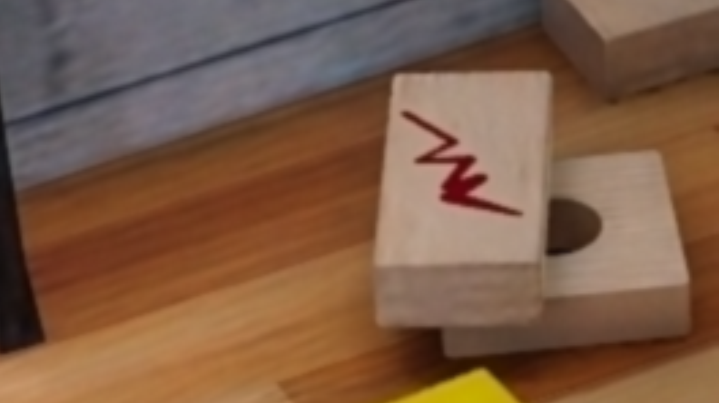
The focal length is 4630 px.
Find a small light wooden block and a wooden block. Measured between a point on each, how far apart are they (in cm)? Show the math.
Small light wooden block: at (657, 17), depth ≈ 88.0 cm
Wooden block: at (467, 216), depth ≈ 81.5 cm
Offset in the image plane ≈ 5.9 cm
Depth offset = 88.0 - 81.5 = 6.5 cm
Total distance = √(offset in the image plane² + depth offset²) = √(5.9² + 6.5²) = 8.8 cm
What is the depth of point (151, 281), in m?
0.855
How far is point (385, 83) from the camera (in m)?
0.898
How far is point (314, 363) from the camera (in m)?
0.830
